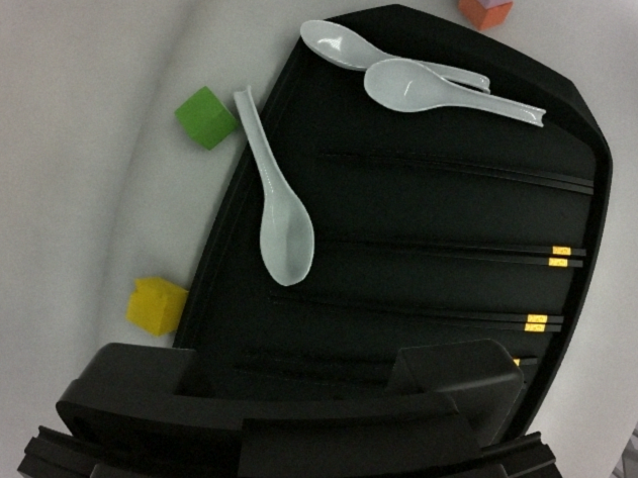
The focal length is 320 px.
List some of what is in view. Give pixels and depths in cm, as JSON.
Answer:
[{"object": "green cube", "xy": [207, 109], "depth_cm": 22.2}, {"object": "orange cube", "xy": [497, 16], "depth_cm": 21.8}, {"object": "white spoon", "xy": [278, 239], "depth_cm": 23.4}]

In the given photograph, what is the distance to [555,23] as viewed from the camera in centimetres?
22.5

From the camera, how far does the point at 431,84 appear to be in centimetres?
22.5

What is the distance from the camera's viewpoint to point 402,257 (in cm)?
22.9

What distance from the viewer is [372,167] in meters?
0.235

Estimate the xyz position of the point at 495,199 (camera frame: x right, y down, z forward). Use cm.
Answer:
(13.6, -3.0, 22.3)

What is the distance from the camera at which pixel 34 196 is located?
0.545ft

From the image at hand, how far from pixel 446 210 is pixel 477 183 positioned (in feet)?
0.113

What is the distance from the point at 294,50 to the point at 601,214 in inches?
11.56

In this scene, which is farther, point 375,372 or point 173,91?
point 173,91

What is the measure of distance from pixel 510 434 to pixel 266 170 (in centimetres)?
29.5

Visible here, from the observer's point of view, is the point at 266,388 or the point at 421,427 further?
the point at 266,388

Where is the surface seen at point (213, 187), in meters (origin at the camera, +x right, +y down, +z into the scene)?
(-0.085, -0.042, 0.252)

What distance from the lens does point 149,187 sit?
0.259m

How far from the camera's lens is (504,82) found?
21.3cm

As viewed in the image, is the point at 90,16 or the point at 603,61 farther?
the point at 603,61

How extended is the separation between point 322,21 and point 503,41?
0.563 ft

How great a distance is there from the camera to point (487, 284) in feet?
0.724
